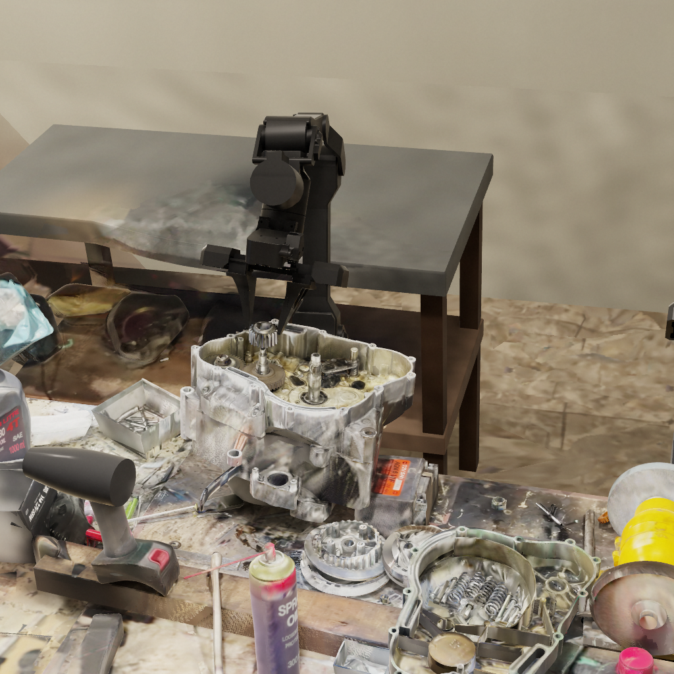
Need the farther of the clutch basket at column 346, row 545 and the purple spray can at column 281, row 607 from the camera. The clutch basket
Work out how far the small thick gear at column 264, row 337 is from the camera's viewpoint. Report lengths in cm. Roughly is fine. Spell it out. One hundred fifty-nine centimetres
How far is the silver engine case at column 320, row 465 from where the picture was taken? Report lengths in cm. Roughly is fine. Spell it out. One hundred fifty-six centimetres
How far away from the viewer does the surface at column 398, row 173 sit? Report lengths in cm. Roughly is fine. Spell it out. Two hundred seventy-four centimetres
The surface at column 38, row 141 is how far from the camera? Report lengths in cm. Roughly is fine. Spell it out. Three hundred centimetres
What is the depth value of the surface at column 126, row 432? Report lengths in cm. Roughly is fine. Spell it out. One hundred eighty-two centimetres
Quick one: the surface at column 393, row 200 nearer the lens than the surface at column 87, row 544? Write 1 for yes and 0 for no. 0
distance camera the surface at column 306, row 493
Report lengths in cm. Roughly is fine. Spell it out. One hundred sixty-one centimetres
